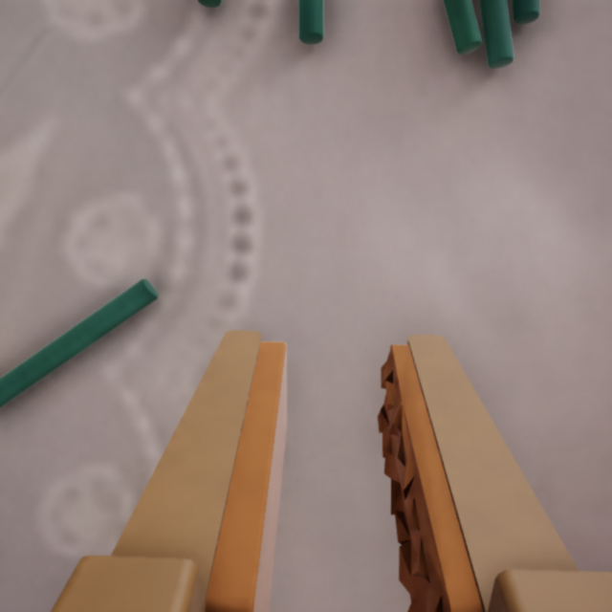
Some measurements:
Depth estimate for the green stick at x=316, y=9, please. 10.7 cm
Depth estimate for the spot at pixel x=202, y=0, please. 10.9 cm
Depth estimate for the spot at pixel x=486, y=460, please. 4.6 cm
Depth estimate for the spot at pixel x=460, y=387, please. 5.6 cm
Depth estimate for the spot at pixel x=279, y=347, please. 6.3 cm
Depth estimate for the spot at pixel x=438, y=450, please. 4.8 cm
